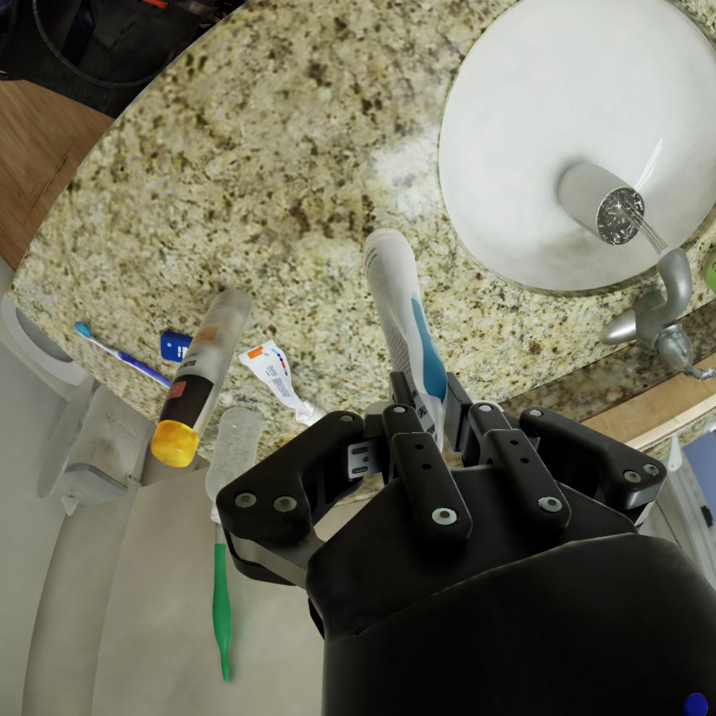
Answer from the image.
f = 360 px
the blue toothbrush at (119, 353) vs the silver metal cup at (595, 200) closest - The silver metal cup
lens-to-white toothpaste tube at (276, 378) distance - 43.7 centimetres
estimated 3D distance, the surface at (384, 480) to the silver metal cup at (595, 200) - 40.5 centimetres
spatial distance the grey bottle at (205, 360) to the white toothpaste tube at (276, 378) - 16.5 centimetres
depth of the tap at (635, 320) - 37.3 centimetres
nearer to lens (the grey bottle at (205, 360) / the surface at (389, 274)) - The surface at (389, 274)
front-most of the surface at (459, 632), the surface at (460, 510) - The surface at (459, 632)
